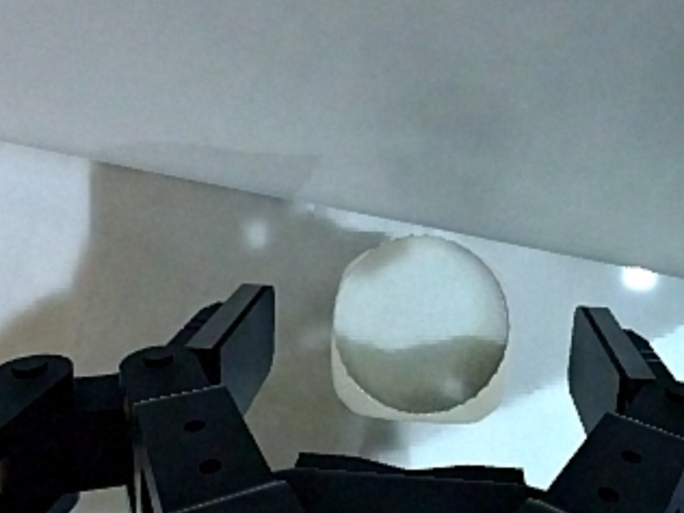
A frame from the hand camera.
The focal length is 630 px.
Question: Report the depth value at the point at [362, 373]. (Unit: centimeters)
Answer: 14.1 cm.

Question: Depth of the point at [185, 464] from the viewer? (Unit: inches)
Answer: Looks like 3.1 in.

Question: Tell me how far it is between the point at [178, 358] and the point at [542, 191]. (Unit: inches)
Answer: Somewhere around 6.3 in.

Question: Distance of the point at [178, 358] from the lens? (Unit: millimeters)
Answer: Depth: 115 mm.

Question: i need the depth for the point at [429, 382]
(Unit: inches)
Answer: Roughly 5.5 in from the viewpoint.

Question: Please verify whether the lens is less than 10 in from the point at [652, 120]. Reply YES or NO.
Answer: YES

